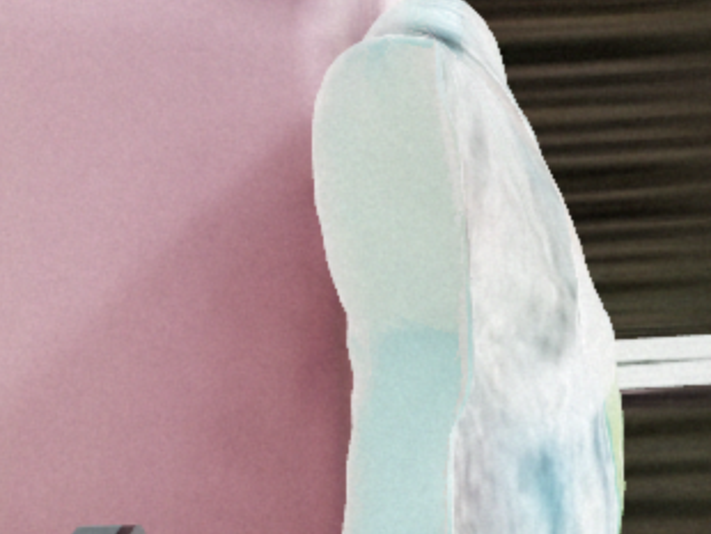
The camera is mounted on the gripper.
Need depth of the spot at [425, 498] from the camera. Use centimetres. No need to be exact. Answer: It's roughly 15 centimetres from the lens.
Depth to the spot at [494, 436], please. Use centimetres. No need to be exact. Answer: Roughly 17 centimetres.
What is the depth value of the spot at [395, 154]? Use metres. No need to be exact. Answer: It's roughly 0.16 metres from the lens.
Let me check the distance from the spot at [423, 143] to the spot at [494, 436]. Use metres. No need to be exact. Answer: Roughly 0.04 metres.
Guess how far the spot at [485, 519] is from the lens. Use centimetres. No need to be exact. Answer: Depth: 16 centimetres.
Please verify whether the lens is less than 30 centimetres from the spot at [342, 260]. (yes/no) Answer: yes
